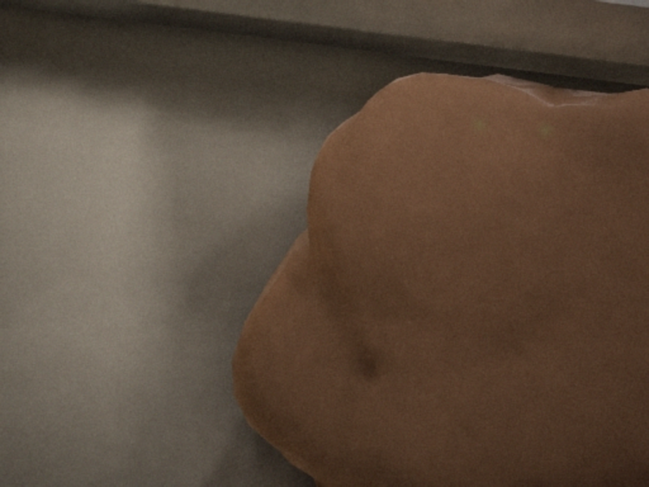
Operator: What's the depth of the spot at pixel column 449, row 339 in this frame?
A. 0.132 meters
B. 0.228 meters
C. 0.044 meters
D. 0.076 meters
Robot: B.
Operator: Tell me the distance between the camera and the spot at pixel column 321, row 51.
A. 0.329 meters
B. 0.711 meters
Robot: A.
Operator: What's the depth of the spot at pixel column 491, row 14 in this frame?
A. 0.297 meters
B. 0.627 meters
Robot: A.
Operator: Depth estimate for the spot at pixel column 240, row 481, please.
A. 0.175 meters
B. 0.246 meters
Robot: B.
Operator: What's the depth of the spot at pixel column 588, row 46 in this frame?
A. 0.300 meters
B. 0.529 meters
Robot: A.
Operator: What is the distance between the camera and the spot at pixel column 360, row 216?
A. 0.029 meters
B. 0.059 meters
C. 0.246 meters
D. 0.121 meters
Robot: C.
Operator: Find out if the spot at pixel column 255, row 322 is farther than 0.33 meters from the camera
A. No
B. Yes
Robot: A.
